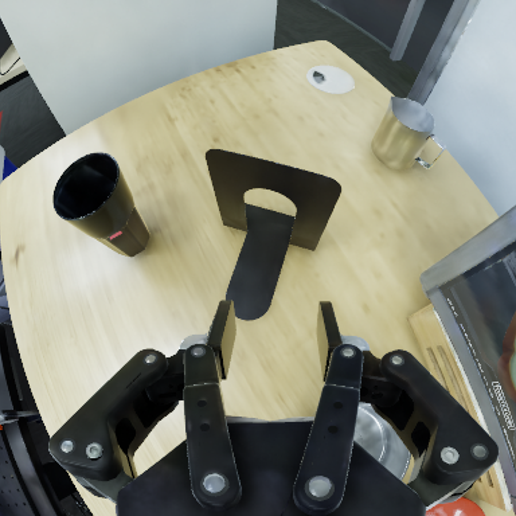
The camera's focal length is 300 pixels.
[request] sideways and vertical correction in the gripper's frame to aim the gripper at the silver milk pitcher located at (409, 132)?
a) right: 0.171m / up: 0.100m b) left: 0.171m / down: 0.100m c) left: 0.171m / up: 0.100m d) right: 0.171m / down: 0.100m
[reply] a
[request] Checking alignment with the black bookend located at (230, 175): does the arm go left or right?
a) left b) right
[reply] a
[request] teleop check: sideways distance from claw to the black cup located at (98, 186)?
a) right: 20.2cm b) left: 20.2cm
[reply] b
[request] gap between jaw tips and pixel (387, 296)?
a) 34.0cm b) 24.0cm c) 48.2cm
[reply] b
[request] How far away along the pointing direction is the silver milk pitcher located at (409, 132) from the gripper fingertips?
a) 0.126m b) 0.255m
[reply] b
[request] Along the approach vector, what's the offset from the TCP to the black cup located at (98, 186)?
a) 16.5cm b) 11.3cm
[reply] a
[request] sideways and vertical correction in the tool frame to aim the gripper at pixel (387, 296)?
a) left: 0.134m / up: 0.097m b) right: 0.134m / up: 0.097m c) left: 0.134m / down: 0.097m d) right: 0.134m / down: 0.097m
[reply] d
